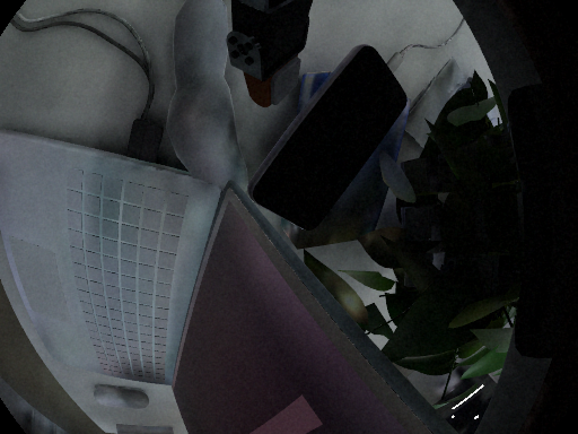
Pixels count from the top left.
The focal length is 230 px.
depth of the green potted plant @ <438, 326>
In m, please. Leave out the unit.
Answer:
0.111
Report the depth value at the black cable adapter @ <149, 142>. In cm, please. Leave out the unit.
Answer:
14.9
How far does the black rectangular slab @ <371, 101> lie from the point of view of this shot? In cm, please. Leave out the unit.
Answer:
16.1
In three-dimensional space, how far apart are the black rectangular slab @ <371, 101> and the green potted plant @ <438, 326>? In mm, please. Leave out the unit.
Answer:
166
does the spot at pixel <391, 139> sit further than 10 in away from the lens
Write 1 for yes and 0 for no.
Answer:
0
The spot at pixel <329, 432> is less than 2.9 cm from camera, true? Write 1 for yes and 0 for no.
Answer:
0
